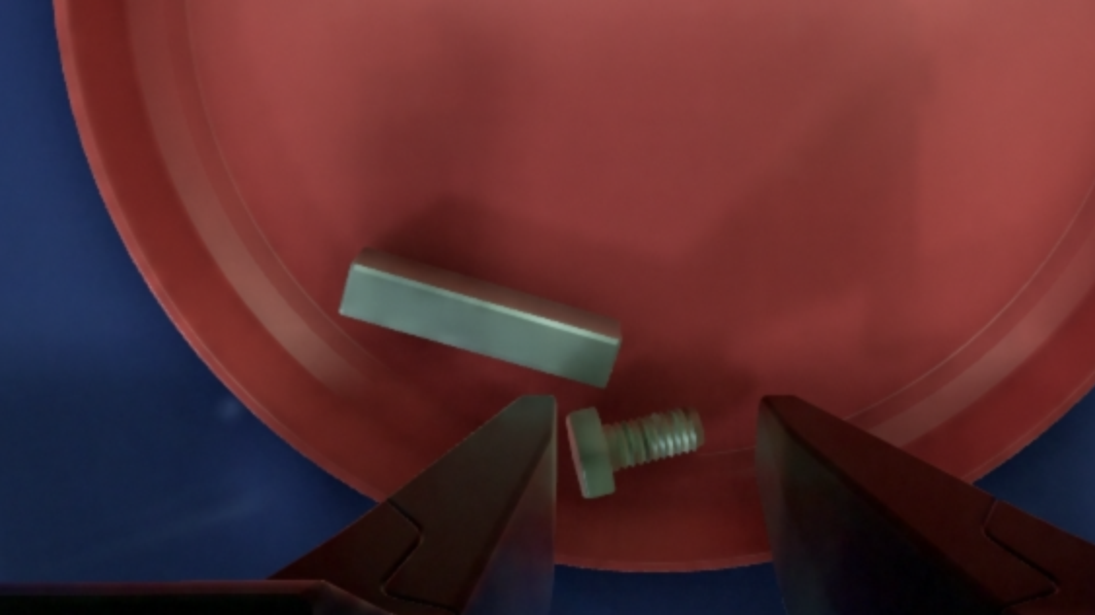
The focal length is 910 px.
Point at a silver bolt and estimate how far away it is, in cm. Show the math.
Position in the image: (646, 434)
Opposite edges: (572, 457), (701, 425)
Size in the image = √((701 − 572)² + (457 − 425)²) = 133 px
Physical size ≈ 1.7 cm
Distance from the camera = focal length × physical size ÷ size in the image = 910 × 1.7 ÷ 133 = 11.6 cm
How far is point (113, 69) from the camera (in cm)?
10.1
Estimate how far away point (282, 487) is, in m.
0.123
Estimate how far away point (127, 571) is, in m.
0.126
